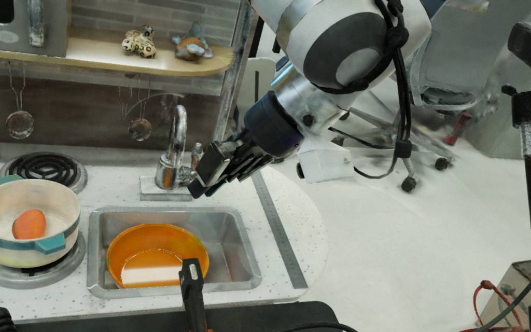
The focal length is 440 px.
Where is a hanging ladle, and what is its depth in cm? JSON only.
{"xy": [143, 128], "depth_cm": 79.8}
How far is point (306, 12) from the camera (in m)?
0.388
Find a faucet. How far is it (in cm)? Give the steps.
Location: (178, 139)
Endpoints: (172, 167), (182, 105)
Size in pixels = sqrt((182 - 172)**2 + (167 - 105)**2) = 63 px
Real size ~ 9.5 cm
Distance from the camera = focal length * real size / size in pixels = 440 * 9.5 / 63 = 66.3 cm
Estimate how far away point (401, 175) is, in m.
2.269
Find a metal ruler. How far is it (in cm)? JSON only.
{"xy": [271, 219], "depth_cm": 81.2}
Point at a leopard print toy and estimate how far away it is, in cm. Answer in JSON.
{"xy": [129, 44], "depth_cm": 63.2}
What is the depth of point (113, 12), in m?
0.701
